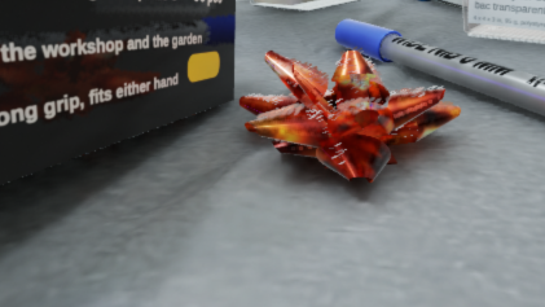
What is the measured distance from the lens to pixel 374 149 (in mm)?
128

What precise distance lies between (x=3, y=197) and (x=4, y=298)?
48 mm

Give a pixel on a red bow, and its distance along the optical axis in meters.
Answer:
(341,139), 0.130 meters

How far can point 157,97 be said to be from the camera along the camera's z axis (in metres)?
0.148

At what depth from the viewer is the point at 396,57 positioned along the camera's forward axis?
22.7 centimetres

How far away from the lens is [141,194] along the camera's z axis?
0.442 feet

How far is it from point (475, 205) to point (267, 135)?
56 mm

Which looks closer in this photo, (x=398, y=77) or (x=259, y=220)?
(x=259, y=220)

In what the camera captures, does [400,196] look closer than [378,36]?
Yes

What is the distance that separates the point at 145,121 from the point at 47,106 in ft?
0.127

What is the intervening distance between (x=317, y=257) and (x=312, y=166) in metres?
0.044

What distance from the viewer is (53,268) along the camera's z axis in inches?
4.20

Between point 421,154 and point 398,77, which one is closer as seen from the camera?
point 421,154

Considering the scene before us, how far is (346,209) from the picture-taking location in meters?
0.123

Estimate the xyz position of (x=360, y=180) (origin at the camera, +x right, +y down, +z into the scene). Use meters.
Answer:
(0.025, 0.008, 0.134)

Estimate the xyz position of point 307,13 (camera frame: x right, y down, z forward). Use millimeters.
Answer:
(31, -123, 401)

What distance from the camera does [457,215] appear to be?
116 mm

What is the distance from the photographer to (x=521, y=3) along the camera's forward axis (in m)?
0.251
